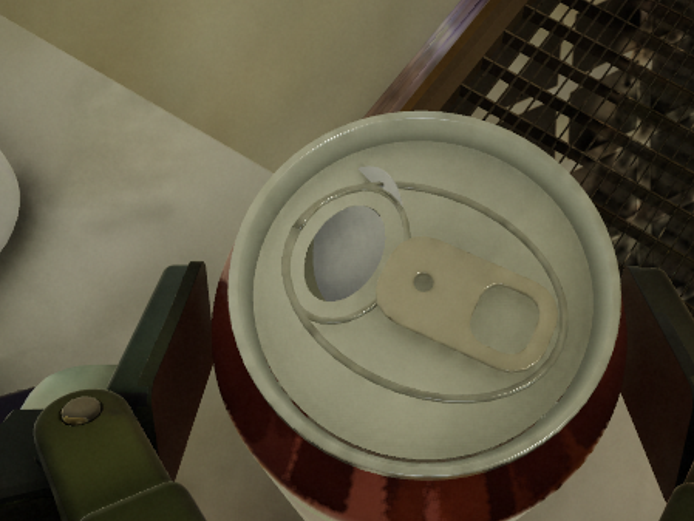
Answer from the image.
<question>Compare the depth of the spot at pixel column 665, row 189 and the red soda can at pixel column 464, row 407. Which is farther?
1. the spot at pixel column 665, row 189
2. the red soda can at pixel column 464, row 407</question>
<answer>1</answer>
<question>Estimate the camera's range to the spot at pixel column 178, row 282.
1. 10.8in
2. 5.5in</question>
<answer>2</answer>
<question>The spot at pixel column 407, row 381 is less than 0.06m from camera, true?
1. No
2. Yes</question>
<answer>1</answer>
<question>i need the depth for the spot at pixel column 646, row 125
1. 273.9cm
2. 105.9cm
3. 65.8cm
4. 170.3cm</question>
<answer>2</answer>
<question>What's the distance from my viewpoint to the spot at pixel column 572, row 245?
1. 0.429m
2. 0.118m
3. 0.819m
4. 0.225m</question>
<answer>2</answer>
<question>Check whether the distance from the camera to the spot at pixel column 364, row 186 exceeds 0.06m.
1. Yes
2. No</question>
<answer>1</answer>
